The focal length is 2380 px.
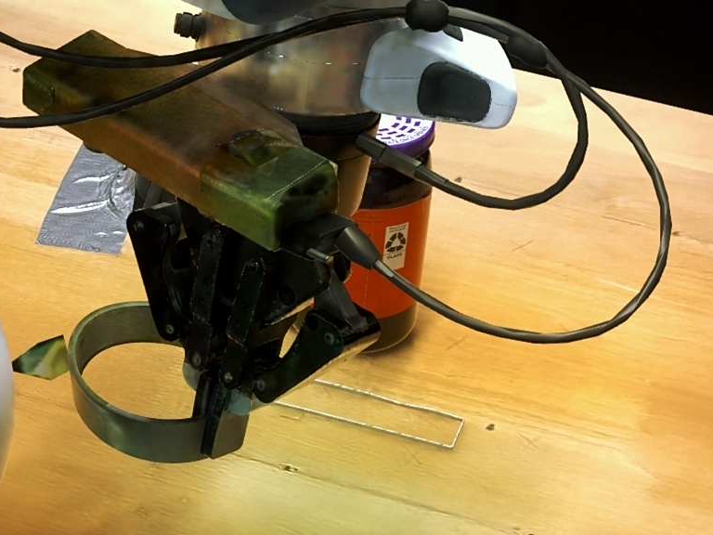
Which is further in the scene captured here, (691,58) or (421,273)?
(691,58)

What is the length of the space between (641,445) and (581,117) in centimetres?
37.3

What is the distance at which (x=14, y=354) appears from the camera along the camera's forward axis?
125.5cm

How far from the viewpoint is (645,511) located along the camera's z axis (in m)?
1.189

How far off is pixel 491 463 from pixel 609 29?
0.694 meters

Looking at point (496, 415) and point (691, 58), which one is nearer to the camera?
point (496, 415)

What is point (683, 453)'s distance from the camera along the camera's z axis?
1231 mm

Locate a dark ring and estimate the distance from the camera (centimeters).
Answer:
(139,430), 103.6 centimeters

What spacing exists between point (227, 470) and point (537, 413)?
0.562 feet

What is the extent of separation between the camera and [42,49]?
36.11 inches

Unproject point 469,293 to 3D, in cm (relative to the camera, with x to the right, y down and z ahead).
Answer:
(6.3, 1.5, 133.6)

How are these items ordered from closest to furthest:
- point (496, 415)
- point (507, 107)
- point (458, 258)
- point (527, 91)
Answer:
1. point (507, 107)
2. point (496, 415)
3. point (458, 258)
4. point (527, 91)

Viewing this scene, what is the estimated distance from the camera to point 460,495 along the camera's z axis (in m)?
1.188

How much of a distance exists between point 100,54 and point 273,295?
5.18 inches

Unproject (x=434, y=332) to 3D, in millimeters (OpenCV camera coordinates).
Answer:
(43, 36, 1302)

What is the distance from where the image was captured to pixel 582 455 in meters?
1.222

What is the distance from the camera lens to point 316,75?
0.934 meters

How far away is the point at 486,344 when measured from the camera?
1297mm
